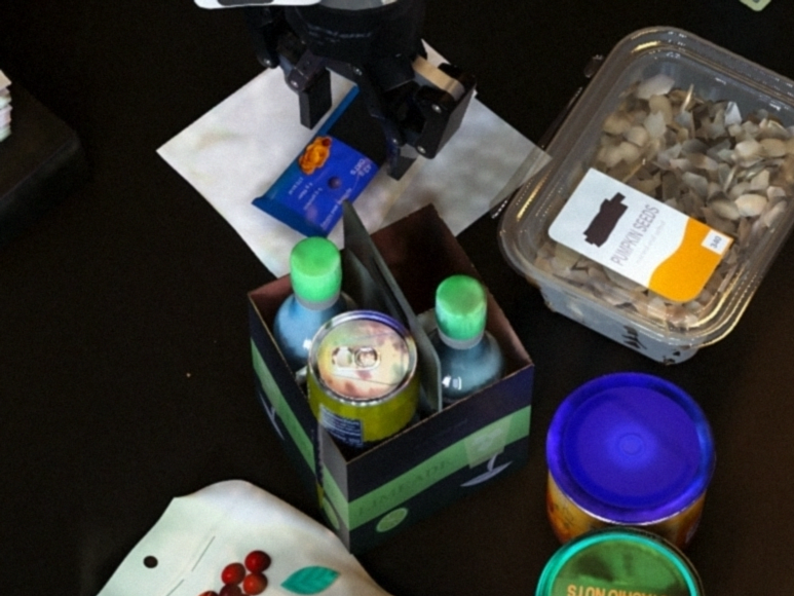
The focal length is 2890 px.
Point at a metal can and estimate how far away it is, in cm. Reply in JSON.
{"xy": [374, 407], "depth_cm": 142.4}
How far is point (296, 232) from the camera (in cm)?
163.4
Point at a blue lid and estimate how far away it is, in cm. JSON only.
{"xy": [619, 437], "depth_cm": 150.9}
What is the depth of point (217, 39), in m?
1.701
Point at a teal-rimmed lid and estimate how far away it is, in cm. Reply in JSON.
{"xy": [618, 580], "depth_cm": 146.9}
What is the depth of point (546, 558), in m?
1.544
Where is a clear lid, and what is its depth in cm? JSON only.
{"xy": [666, 252], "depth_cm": 156.1}
